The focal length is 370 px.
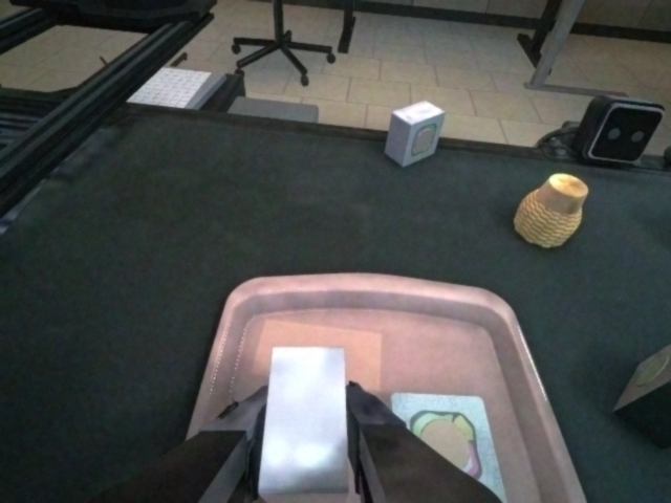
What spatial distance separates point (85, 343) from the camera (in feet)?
0.582

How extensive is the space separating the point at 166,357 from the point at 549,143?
0.350 meters

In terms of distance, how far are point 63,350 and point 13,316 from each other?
0.121 feet

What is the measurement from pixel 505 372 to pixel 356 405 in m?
0.106

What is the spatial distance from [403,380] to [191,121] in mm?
275

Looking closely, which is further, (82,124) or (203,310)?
(82,124)

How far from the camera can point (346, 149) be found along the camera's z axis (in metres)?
0.301

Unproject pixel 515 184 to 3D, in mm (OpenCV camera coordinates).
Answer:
(138, -51, 282)

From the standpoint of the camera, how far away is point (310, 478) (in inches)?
3.39

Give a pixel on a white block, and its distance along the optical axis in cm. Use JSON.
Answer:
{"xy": [299, 376], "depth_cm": 10.2}

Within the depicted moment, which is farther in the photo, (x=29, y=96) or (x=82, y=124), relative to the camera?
(x=29, y=96)

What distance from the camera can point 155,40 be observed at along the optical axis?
0.391 m

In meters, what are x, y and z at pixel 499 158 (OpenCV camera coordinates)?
(0.136, -0.077, 0.304)

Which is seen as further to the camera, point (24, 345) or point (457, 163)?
point (457, 163)

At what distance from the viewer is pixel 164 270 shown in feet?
0.685

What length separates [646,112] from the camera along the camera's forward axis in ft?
0.900

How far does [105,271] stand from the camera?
0.675 ft

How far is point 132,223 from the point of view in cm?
23.2
